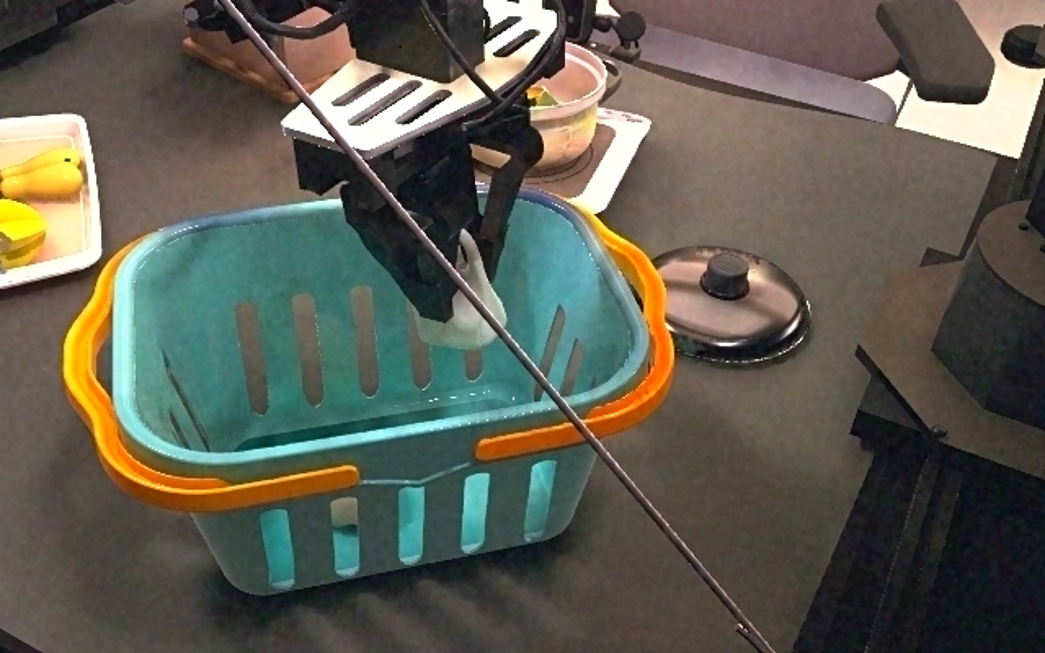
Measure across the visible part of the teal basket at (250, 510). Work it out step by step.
Actual span ≈ 23.0 cm
Edge pixels: (121, 249), (474, 554)
Apparent span = √((474 - 121)² + (554 - 249)²) = 467 px
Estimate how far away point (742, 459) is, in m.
0.605
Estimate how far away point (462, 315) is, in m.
0.497
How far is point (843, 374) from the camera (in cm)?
66.5
